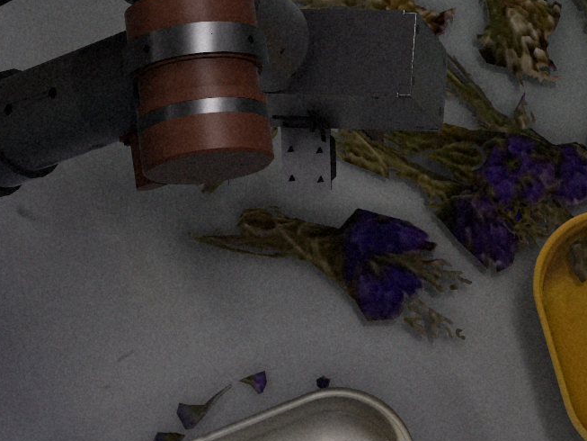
Does the loose floret @ (195, 413) appear deeper in the image than pixel (31, 96)? Answer yes or no.
yes
Does pixel (79, 121) appear deeper in the image than pixel (518, 61)? Answer yes or no.
no
Does pixel (319, 237) appear deeper in the image than pixel (146, 156)? Answer yes or no.
yes
If I'm looking through this camera, how far away is pixel (322, 1) in centimetres? Roughly is fine. Spell it out.
one hundred twenty-seven centimetres
How far is pixel (146, 156) from the loose floret @ (195, 413) in centimetres? Roughly is fine. Spell it out.
forty-seven centimetres
At what distance from the camera does pixel (381, 238) appear in centimetres? Roughly is fine. Spell it out.
one hundred twenty-two centimetres
Can you measure pixel (518, 61) to pixel (322, 1) in centimetres? Roughly is fine. Spell it out.
fourteen centimetres
